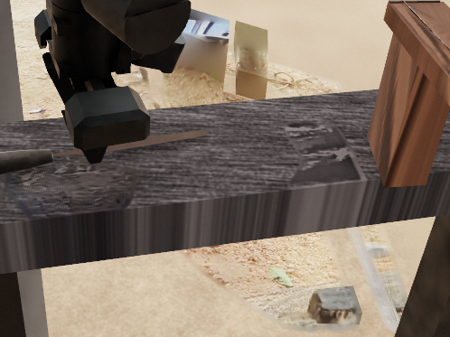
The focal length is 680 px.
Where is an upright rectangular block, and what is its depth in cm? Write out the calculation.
Location: (252, 74)
Edge pixels: (234, 60), (268, 60)
Apparent span = 268 - 234 = 34 px
Real span ≈ 12.0 cm
Distance from the camera = focal length * real span / apparent span = 680 * 12.0 / 34 = 240.0 cm
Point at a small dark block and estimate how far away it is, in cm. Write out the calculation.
Location: (342, 304)
Edge pixels: (311, 308), (359, 304)
Apparent span = sqrt((359 - 311)^2 + (308 - 304)^2) = 48 px
Real span ≈ 10.8 cm
Distance from the camera = focal length * real span / apparent span = 680 * 10.8 / 48 = 153.0 cm
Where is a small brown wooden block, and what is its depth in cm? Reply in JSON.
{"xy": [428, 71], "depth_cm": 53.7}
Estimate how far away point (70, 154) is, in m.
0.639
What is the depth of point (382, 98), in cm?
64.9
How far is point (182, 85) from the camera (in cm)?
226.0
